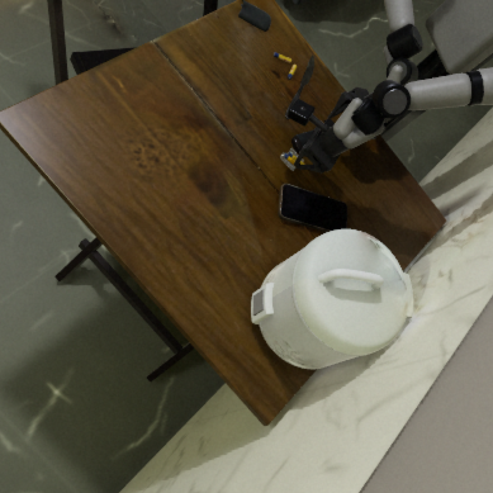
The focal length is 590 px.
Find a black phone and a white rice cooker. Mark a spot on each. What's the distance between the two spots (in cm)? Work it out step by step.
Black phone: at (297, 205), depth: about 128.1 cm
White rice cooker: at (345, 271), depth: about 96.5 cm
Offset across the image: about 17.2 cm
Depth offset = 128.1 - 96.5 = 31.6 cm
Total distance = sqrt(offset across the image^2 + depth offset^2) = sqrt(17.2^2 + 31.6^2) = 36.0 cm
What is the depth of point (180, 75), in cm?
123.9
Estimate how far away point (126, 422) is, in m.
1.705
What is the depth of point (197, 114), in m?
1.231
